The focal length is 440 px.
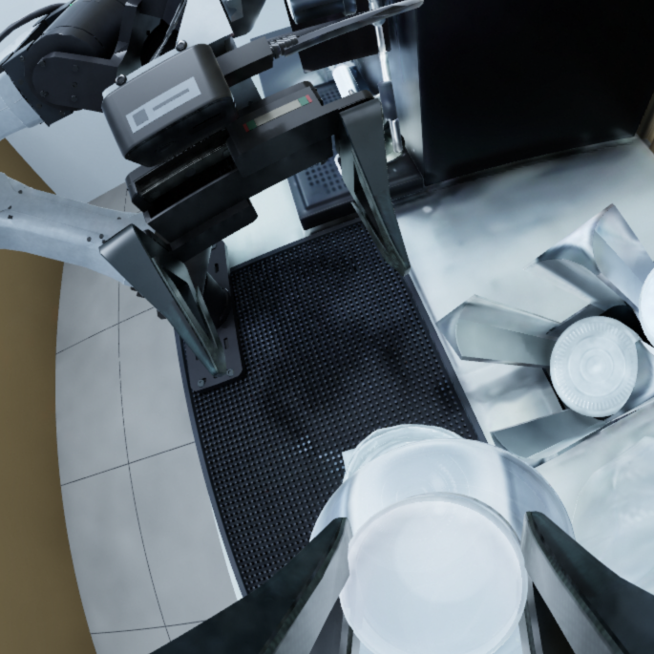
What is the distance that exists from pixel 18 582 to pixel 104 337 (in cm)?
104.6

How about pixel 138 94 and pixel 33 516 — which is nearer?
pixel 138 94

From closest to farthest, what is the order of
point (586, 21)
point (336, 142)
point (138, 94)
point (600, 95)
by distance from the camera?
point (138, 94), point (336, 142), point (586, 21), point (600, 95)

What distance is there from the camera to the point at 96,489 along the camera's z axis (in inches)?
58.91

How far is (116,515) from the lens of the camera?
1434mm

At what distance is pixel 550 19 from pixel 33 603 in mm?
1951

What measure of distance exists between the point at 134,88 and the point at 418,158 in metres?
0.457

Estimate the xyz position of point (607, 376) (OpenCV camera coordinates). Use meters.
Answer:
(0.251, 0.044, 0.337)

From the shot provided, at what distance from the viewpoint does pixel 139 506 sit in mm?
1425

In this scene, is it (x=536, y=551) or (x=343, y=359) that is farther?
(x=343, y=359)

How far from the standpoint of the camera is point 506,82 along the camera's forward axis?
410 millimetres

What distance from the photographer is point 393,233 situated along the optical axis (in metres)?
0.197

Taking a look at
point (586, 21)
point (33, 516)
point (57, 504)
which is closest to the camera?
point (586, 21)

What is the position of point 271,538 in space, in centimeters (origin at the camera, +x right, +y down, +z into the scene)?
(-6.6, 21.6, 41.9)

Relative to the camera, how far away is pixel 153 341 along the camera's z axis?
5.544ft

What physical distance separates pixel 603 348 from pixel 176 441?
144.9 cm

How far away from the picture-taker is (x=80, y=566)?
138.7cm

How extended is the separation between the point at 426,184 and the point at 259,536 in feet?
1.523

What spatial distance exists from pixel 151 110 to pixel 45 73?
14.4 cm

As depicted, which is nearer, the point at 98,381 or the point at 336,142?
the point at 336,142

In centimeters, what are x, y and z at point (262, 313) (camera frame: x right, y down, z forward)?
(-7.9, -1.6, 53.4)

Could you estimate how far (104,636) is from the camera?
1.255 m

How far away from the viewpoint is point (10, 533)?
1.173m
